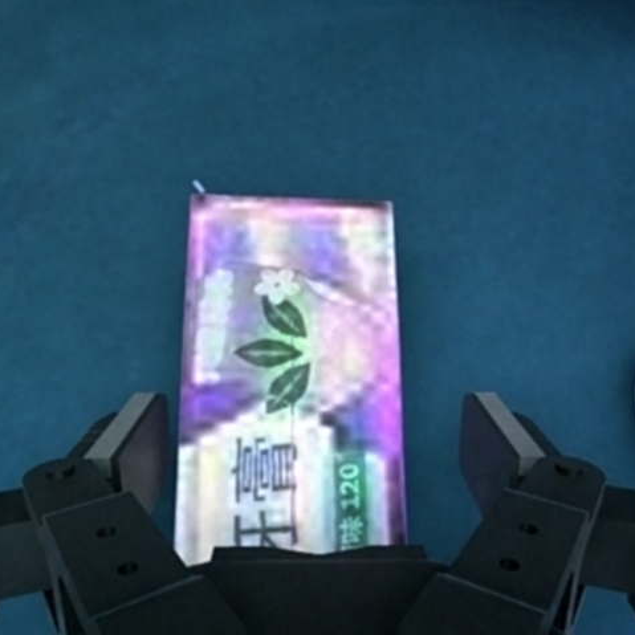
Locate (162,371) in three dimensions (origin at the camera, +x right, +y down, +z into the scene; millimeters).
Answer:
(-48, 17, 185)

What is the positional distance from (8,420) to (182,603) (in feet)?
0.467

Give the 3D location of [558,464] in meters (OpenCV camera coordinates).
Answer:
(0.043, 0.026, 0.103)

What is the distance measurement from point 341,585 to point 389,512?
0.063 metres

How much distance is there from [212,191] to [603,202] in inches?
5.33

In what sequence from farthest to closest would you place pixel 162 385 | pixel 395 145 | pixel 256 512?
pixel 395 145, pixel 162 385, pixel 256 512

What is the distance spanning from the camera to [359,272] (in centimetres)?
15.4

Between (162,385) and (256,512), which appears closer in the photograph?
(256,512)

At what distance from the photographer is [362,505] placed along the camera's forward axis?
0.137 metres

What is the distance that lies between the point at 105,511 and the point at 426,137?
0.173 metres

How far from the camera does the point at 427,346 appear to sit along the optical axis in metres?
0.190

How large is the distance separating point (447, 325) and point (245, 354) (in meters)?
0.076

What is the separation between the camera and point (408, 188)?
20.7cm

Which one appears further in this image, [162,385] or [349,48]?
[349,48]

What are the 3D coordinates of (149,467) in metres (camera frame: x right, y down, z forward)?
(-0.037, 0.033, 0.130)

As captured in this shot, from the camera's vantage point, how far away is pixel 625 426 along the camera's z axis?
185mm

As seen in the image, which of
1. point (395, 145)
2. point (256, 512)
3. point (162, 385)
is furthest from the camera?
point (395, 145)

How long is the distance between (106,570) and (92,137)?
173 mm

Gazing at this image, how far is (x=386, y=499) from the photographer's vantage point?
137 mm

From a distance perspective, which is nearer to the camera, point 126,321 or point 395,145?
point 126,321

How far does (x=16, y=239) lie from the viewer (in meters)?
0.196

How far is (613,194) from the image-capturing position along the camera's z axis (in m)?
0.209

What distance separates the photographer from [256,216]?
6.19 inches
